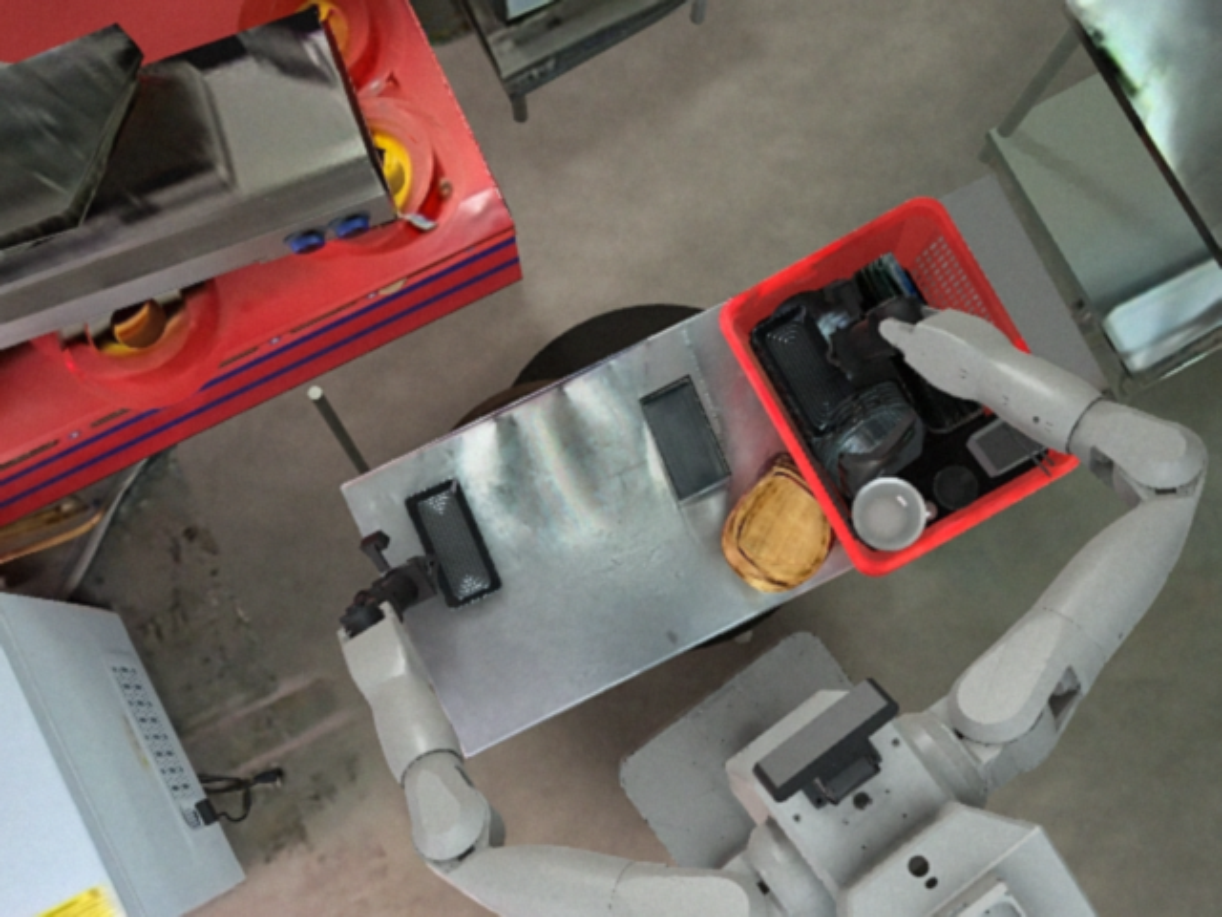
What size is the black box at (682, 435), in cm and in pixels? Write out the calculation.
Physical span ≈ 18.8 cm
Edges: (662, 387), (705, 490)
Apparent span = sqrt((705 - 662)^2 + (490 - 387)^2) = 112 px
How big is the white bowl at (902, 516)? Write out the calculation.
Physical span ≈ 11.9 cm
Edges: (851, 513), (926, 513)
Apparent span = 926 - 851 = 75 px
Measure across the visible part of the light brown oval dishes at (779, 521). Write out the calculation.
Physical span ≈ 15.1 cm
Edges: (750, 504), (828, 551)
Apparent span = sqrt((828 - 750)^2 + (551 - 504)^2) = 91 px
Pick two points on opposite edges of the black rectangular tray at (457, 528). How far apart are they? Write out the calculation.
Physical span ≈ 20.9 cm
Edges: (429, 487), (477, 600)
Apparent span = sqrt((477 - 429)^2 + (600 - 487)^2) = 123 px
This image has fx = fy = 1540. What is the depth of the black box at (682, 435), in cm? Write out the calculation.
Depth = focal length * physical span / apparent span = 1540 * 18.8 / 112 = 258.5 cm
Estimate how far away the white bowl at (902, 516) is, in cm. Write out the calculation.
Depth = focal length * physical span / apparent span = 1540 * 11.9 / 75 = 244.3 cm
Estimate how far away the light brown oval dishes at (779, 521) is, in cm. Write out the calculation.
Depth = focal length * physical span / apparent span = 1540 * 15.1 / 91 = 255.5 cm
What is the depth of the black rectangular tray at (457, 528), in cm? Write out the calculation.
Depth = focal length * physical span / apparent span = 1540 * 20.9 / 123 = 261.7 cm
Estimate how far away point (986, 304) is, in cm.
254.4
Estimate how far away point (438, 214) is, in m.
2.731
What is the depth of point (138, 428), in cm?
306.3
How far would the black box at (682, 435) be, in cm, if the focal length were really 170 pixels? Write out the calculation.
Depth = focal length * physical span / apparent span = 170 * 18.8 / 112 = 28.5 cm
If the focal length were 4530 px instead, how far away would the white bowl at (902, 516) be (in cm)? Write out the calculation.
Depth = focal length * physical span / apparent span = 4530 * 11.9 / 75 = 718.8 cm
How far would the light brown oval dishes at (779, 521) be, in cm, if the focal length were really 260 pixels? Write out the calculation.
Depth = focal length * physical span / apparent span = 260 * 15.1 / 91 = 43.1 cm
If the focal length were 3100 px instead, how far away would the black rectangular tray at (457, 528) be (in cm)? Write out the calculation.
Depth = focal length * physical span / apparent span = 3100 * 20.9 / 123 = 526.7 cm
